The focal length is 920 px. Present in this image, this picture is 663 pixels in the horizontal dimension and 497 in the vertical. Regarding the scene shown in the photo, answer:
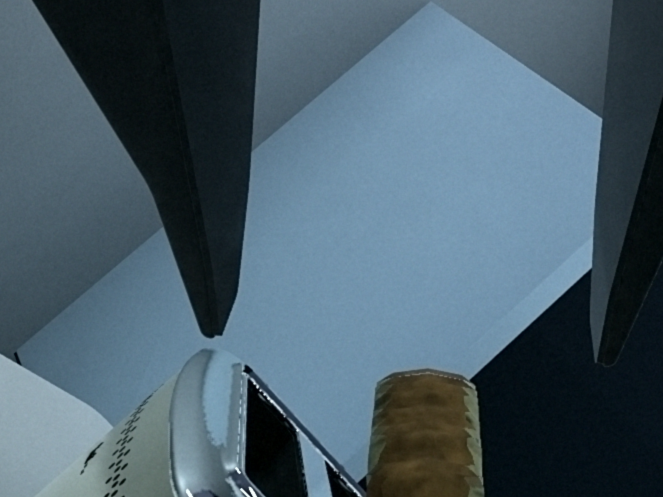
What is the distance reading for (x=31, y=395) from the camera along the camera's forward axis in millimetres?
768

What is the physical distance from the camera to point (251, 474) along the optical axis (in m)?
0.490

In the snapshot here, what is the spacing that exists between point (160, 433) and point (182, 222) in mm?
246

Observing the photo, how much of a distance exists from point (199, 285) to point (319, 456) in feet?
1.189

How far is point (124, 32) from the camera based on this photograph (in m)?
0.117

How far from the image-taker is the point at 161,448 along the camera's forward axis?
35.0 centimetres

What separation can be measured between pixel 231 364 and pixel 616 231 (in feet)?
1.224

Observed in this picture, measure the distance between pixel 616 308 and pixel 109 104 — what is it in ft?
0.249

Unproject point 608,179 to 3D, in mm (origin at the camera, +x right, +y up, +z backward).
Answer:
(43, 11, -141)

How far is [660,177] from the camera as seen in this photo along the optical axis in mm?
118

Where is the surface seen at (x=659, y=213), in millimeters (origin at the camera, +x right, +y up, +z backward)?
(44, 5, -121)

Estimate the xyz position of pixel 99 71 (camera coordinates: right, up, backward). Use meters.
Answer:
(-0.029, 0.023, -0.121)

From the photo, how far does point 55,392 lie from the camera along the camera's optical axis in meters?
0.814

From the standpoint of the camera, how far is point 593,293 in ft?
0.479

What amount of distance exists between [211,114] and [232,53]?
14mm

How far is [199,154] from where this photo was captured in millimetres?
131

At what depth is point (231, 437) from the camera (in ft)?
1.214
